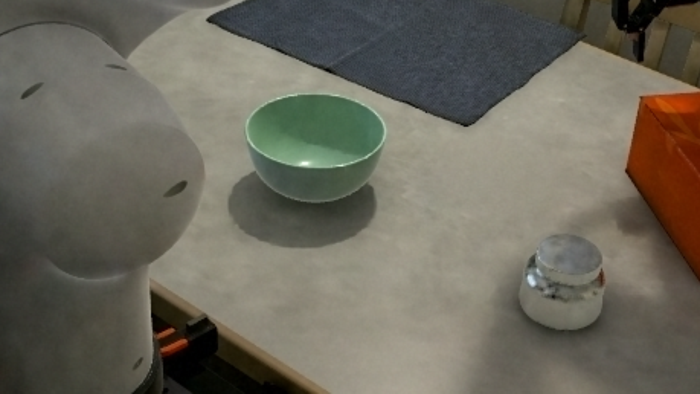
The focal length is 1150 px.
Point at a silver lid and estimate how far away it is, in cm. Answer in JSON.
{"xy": [578, 269], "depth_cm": 108.9}
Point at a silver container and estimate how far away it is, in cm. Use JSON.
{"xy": [546, 292], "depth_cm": 109.1}
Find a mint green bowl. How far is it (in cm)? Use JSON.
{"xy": [279, 142], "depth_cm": 129.0}
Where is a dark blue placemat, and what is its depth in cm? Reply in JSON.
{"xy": [456, 46], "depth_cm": 157.7}
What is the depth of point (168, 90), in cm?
141.1
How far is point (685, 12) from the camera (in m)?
1.598
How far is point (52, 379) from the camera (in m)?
0.696
